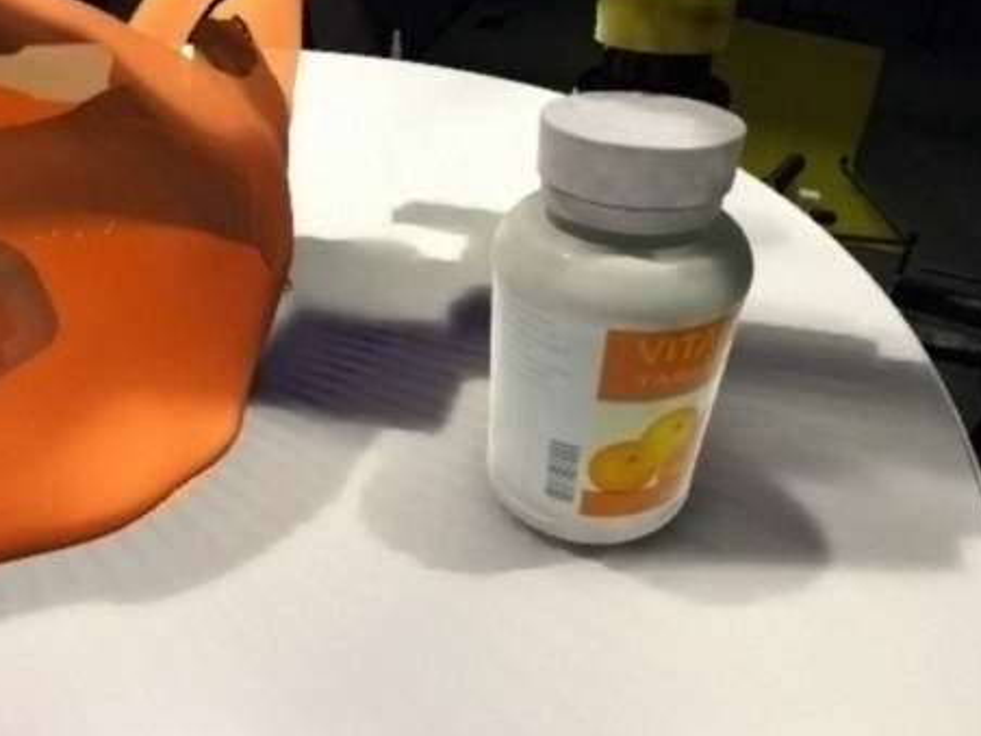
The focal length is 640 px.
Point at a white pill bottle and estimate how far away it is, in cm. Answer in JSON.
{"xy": [582, 302], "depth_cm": 12.1}
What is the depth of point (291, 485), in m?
0.178
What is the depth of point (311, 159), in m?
0.387
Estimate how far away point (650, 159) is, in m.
0.110
